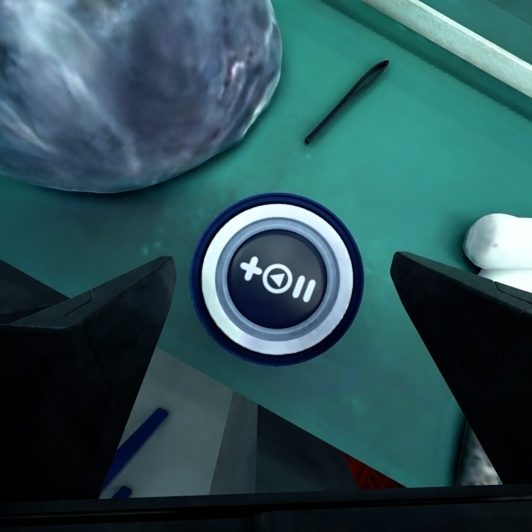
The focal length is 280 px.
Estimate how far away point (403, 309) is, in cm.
23.2
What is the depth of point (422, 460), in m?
0.230
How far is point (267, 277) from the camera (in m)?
0.133
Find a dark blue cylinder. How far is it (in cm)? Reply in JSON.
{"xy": [306, 274], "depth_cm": 13.4}
